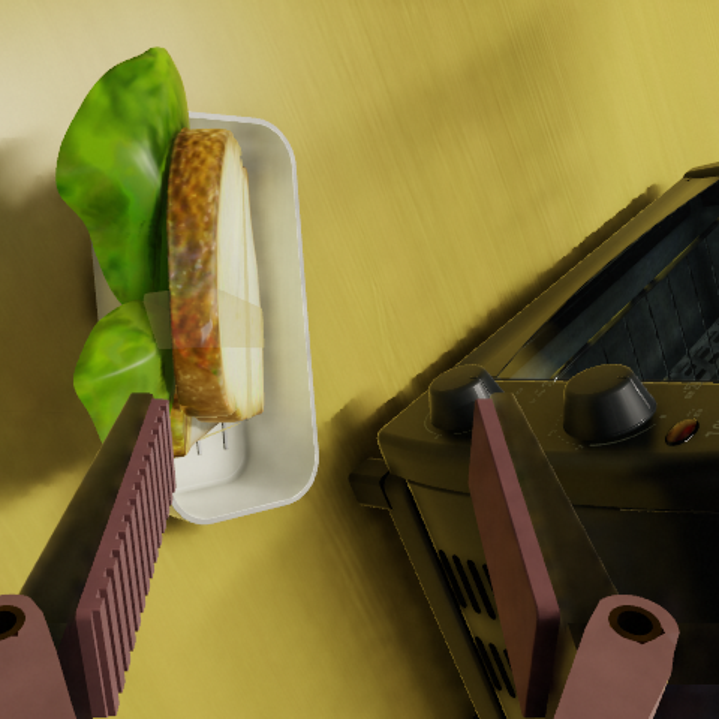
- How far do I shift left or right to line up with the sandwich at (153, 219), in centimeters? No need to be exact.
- left: 5 centimeters
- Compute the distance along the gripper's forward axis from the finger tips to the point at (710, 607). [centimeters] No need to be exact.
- 11 centimeters
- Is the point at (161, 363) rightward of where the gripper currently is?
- no
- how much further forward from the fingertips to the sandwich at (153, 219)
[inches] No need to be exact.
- 4 inches
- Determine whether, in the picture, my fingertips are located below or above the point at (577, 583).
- above
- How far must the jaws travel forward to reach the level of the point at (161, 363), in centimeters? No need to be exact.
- 9 centimeters
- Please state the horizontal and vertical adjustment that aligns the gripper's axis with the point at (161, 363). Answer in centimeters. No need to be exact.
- left: 5 centimeters, then down: 3 centimeters
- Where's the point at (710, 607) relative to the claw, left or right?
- right
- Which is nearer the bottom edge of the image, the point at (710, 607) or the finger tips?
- the point at (710, 607)
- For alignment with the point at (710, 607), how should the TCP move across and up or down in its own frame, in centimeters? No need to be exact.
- right: 14 centimeters, then down: 15 centimeters
